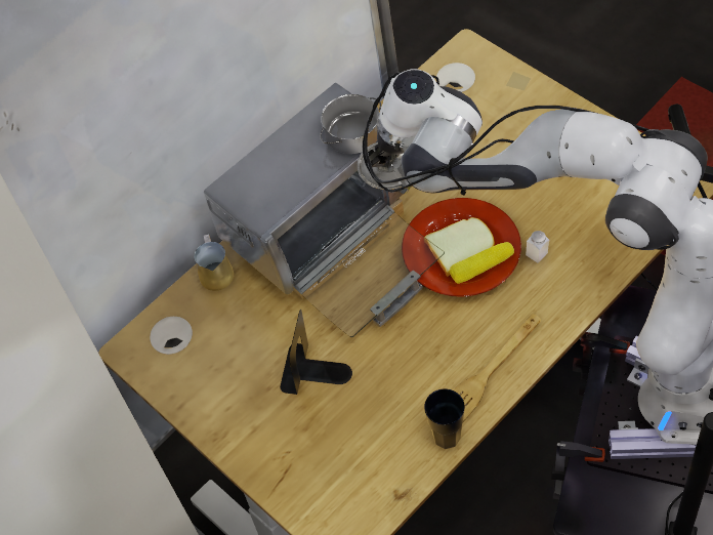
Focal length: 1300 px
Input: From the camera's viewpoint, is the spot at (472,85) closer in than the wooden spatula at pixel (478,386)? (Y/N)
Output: N.
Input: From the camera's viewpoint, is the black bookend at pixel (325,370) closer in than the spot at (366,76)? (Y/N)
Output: Y.
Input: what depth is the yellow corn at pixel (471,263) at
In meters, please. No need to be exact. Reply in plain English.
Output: The image puts the yellow corn at pixel (471,263) at a depth of 2.7 metres.
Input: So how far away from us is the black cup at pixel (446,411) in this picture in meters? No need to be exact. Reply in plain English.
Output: The black cup at pixel (446,411) has a depth from the camera of 2.6 metres.
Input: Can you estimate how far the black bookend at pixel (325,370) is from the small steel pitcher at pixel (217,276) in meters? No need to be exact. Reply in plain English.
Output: The distance from the small steel pitcher at pixel (217,276) to the black bookend at pixel (325,370) is 0.3 metres.
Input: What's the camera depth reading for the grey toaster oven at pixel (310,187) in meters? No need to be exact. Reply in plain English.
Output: From the lens, the grey toaster oven at pixel (310,187) is about 2.7 metres away.
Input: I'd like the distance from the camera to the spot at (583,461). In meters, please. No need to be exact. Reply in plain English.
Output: In camera coordinates, the spot at (583,461) has a depth of 2.6 metres.
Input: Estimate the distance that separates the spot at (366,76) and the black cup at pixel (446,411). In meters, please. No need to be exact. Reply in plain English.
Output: The distance separating the spot at (366,76) and the black cup at pixel (446,411) is roughly 0.9 metres.
